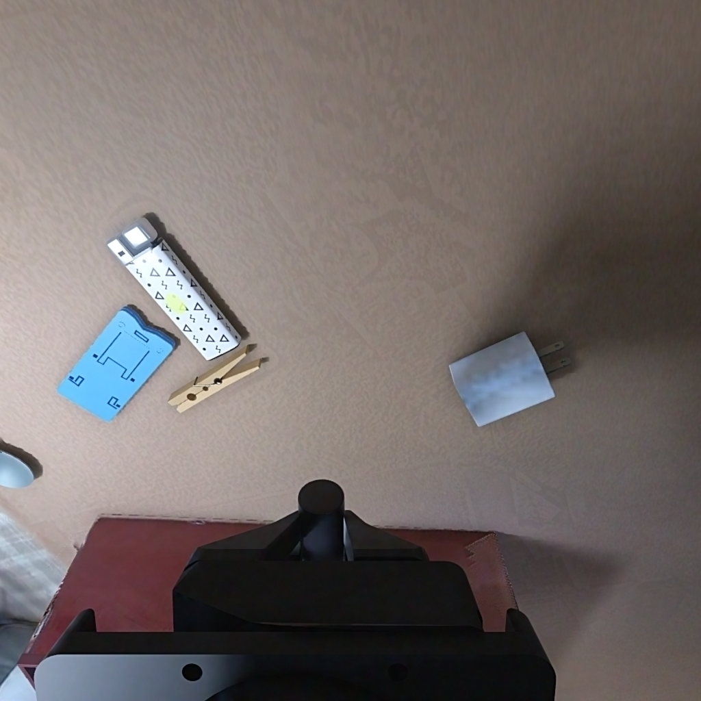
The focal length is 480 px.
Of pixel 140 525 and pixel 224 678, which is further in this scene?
pixel 140 525

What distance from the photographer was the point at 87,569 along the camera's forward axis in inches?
13.11

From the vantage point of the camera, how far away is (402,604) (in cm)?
10.6

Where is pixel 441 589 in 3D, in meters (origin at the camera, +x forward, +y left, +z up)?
(0.110, -0.021, -0.054)

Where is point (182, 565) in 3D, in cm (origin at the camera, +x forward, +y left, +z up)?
(33.9, 11.9, -15.2)

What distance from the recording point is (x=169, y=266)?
244mm

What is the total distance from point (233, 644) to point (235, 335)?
19.4 cm

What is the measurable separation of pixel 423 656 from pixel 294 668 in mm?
25

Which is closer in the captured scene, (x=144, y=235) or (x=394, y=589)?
(x=394, y=589)

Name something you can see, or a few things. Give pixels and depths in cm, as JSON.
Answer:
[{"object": "white charger plug", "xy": [512, 375], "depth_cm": 26.4}, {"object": "blue rectangular block", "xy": [120, 374], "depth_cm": 28.8}, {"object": "white patterned lighter", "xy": [159, 269], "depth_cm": 24.5}, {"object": "wooden clothes peg", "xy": [190, 391], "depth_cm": 29.1}]

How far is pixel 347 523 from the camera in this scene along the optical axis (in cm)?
16.4

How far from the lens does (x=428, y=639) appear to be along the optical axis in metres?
0.096

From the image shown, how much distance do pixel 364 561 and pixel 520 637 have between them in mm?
38

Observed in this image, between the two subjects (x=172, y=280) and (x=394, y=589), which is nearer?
(x=394, y=589)

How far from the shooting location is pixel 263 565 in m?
0.118

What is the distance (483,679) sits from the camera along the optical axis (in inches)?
3.69

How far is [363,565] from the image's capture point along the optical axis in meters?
0.118
